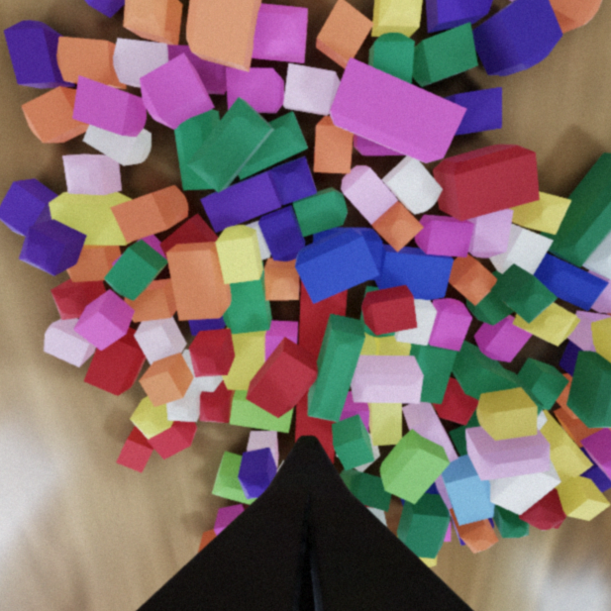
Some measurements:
Q1. Taking depth into account, what's the distance between the loose green brick at [520, 282] and the loose orange brick at [167, 370]? Use m.
A1. 0.082 meters.

Q2. If you stretched a string from the loose purple brick at [501, 42] straight to the loose magenta brick at [403, 112], how long would it be? Use m.
A2. 0.022 meters.

Q3. By what amount is the loose red brick at [265, 392] deeper than the loose magenta brick at [403, 112]? Use m.
A3. 0.021 meters.

Q4. Find the distance between the loose green brick at [520, 282] and the camera. Use m.
A4. 0.093 meters.

Q5. Which of these two is further from the camera: the loose purple brick at [501, 42], the loose orange brick at [167, 370]?
A5. The loose orange brick.

Q6. Is pixel [104, 579] or is pixel [37, 54] the farther one from the camera?
A6. Pixel [104, 579].

